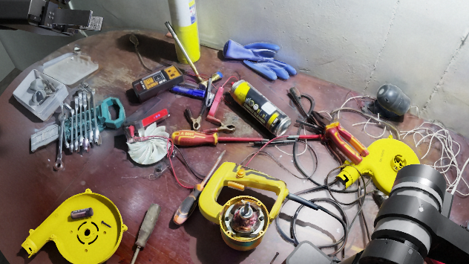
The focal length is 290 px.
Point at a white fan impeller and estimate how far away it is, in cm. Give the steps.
Location: (145, 155)
Opposite edges: (131, 157), (169, 133)
Apparent size = sqrt((169 - 131)^2 + (157 - 133)^2) = 45 px
Physical size ≈ 10.4 cm
Depth = focal length * physical size / apparent size = 290 * 10.4 / 45 = 67.0 cm
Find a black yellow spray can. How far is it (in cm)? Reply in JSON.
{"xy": [274, 123], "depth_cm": 62.0}
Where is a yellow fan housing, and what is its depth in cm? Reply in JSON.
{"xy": [61, 220], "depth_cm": 53.0}
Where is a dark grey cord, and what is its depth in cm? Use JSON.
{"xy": [345, 227], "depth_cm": 46.2}
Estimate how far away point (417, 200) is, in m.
0.185
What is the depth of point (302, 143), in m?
0.636
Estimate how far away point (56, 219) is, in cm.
52.8
